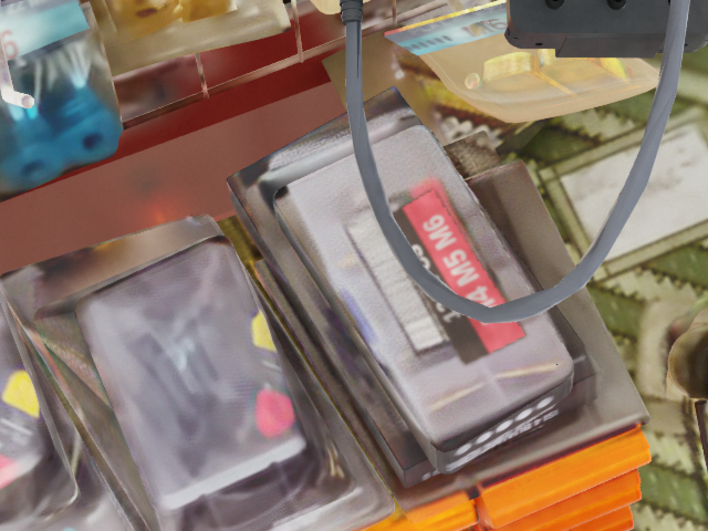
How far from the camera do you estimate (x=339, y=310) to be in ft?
2.384

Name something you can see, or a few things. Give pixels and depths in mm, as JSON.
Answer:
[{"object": "orange box", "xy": [602, 514], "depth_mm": 785}, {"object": "clear box", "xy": [200, 416], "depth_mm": 706}, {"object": "dark flat box", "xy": [249, 181], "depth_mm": 759}, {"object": "wire wall grid", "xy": [142, 118], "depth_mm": 925}, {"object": "grey flat pack", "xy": [624, 396], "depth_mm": 750}]

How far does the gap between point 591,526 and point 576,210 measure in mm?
244

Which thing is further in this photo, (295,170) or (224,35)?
(224,35)

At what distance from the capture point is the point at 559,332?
0.730m

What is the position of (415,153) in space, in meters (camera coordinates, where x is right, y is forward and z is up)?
(0.023, 0.742, 0.042)

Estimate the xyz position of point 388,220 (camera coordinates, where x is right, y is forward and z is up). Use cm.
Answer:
(1.0, 56.7, 1.3)

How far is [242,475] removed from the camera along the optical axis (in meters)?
0.698

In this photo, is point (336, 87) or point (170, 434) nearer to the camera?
point (170, 434)

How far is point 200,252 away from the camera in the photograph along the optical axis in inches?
28.87

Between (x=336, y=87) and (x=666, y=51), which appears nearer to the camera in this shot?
(x=666, y=51)

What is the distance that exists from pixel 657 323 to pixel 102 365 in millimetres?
370

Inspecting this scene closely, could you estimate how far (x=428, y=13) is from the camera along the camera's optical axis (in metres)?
1.038

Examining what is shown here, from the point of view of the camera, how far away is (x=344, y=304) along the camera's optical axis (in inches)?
28.22

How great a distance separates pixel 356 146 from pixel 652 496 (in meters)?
0.427

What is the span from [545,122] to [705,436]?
19.9cm

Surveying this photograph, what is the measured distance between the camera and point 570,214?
1017 millimetres

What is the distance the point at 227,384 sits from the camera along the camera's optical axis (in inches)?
28.01
